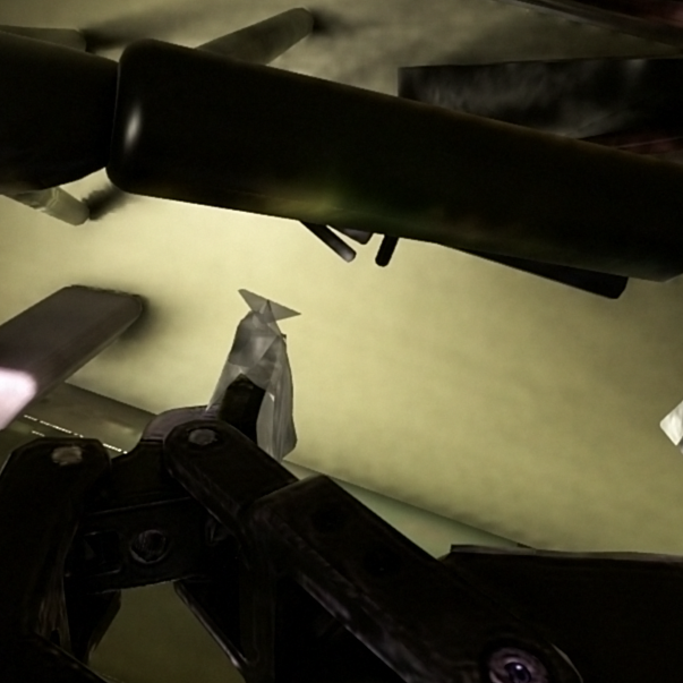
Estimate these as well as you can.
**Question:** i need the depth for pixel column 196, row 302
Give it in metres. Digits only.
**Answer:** 0.311

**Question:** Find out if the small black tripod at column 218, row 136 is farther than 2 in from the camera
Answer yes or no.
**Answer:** yes

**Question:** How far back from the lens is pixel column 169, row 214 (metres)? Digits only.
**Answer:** 0.300

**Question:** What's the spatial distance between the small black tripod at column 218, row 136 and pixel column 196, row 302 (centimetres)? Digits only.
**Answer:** 23.8

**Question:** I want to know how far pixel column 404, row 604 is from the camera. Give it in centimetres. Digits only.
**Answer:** 7.8

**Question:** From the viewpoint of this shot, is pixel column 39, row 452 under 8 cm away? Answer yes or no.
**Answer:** no

